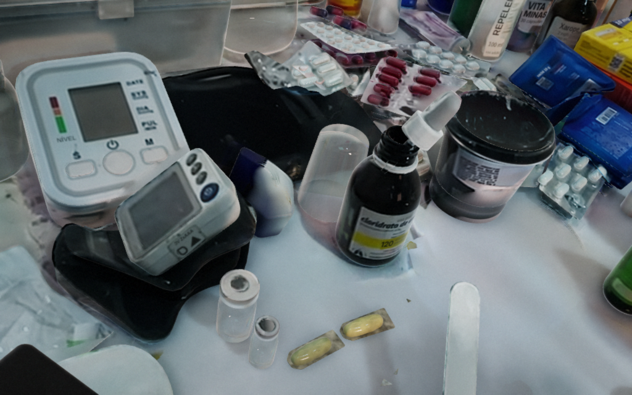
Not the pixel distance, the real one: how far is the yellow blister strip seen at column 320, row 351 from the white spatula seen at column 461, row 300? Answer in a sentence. The white spatula seen at column 461, row 300 lies at a distance from the yellow blister strip seen at column 320, row 351 of about 3.8 in.
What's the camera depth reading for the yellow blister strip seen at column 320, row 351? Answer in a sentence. The image puts the yellow blister strip seen at column 320, row 351 at a depth of 14.4 in.
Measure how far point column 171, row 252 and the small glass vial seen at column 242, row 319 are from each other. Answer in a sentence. The direct distance between point column 171, row 252 and the small glass vial seen at column 242, row 319 works out to 2.2 in.
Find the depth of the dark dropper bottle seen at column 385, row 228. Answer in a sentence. The camera is separated from the dark dropper bottle seen at column 385, row 228 by 15.7 in.
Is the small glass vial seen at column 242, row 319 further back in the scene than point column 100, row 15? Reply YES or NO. NO
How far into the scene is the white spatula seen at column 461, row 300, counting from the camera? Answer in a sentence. The white spatula seen at column 461, row 300 is at a depth of 12.8 in.
